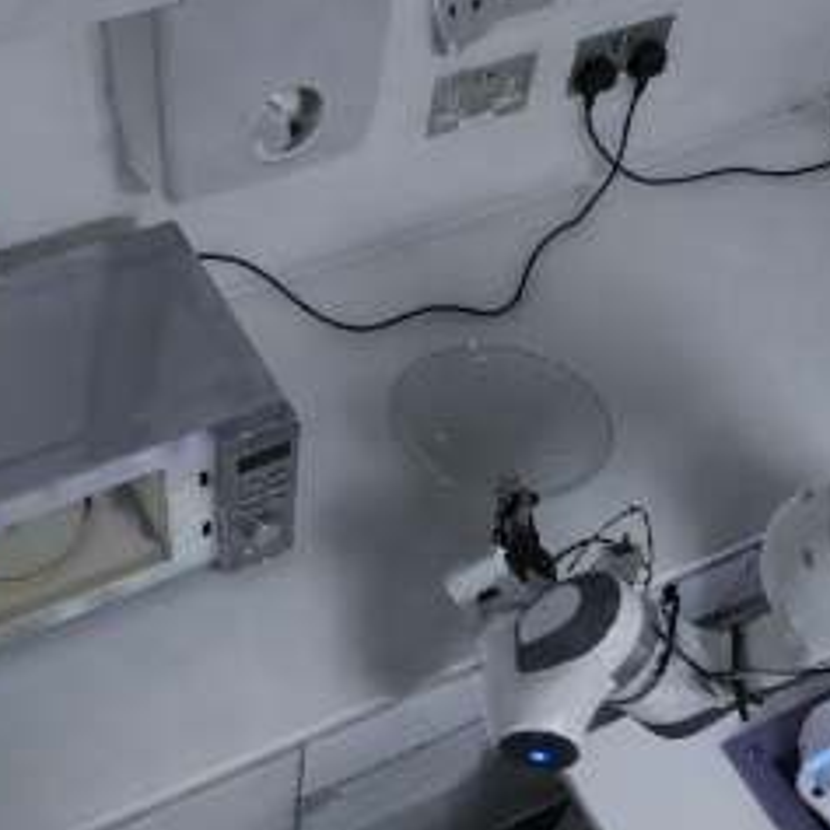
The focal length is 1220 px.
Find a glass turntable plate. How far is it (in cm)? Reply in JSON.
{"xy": [467, 407], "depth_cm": 138.6}
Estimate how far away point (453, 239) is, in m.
1.64
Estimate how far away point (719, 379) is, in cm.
150.8
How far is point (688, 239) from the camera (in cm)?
165.0
